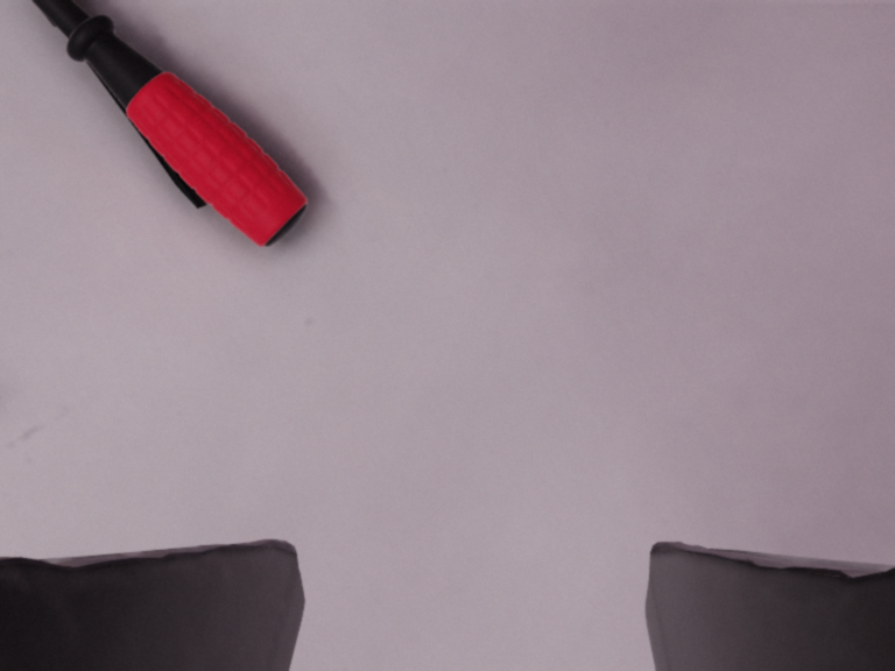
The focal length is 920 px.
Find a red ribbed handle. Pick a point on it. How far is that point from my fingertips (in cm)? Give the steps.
Where the fingertips would meet: pixel (475, 534), depth ≈ 11.7 cm
Red ribbed handle: pixel (211, 138), depth ≈ 26.7 cm
Forward = object depth - fingertip depth = 26.7 - 11.7 = 15.0 cm
Right of the fingertips ≈ -8.2 cm
Down from the fingertips ≈ -8.2 cm
Total distance = sqrt(forward^2 + right^2 + down^2) = sqrt(15.0^2 + (-8.2)^2 + (-8.2)^2) = 19.0 cm
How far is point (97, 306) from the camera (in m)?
0.28
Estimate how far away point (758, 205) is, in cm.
34.2
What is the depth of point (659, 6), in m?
0.34
